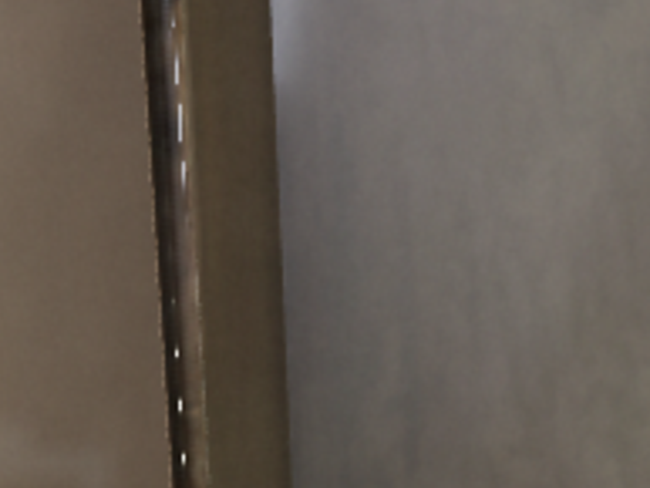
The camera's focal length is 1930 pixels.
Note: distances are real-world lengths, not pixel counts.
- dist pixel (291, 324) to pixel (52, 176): 75 mm.
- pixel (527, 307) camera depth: 167 mm.
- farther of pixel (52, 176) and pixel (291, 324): Pixel (52, 176).
